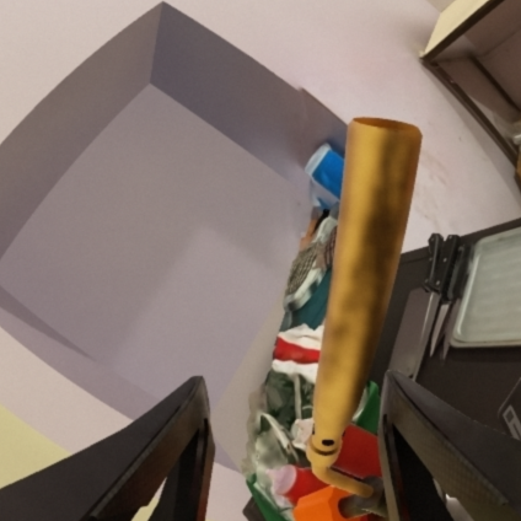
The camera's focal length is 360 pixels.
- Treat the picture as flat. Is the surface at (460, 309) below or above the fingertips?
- above
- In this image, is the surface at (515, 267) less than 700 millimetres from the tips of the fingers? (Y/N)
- Y
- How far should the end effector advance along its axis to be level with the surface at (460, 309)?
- ~289 millimetres
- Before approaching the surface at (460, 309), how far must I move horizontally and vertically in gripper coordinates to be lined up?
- right by 226 millimetres, then down by 152 millimetres
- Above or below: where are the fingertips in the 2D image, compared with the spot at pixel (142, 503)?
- above
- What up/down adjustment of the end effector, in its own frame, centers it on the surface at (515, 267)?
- down by 90 millimetres
